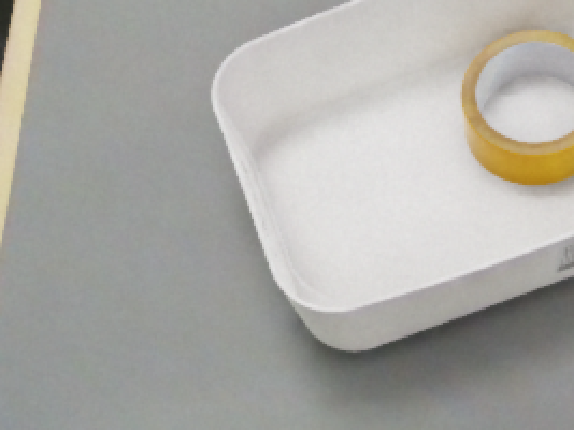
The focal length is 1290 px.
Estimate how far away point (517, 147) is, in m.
0.813
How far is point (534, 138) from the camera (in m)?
0.858
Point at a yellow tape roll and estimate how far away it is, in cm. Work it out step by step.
Pixel: (501, 65)
Edges: (535, 30), (535, 184)
Apparent span = 184 - 30 = 154 px
Physical span: about 10.2 cm
Depth = focal length * physical span / apparent span = 1290 * 10.2 / 154 = 85.4 cm
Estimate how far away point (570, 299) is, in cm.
81.2
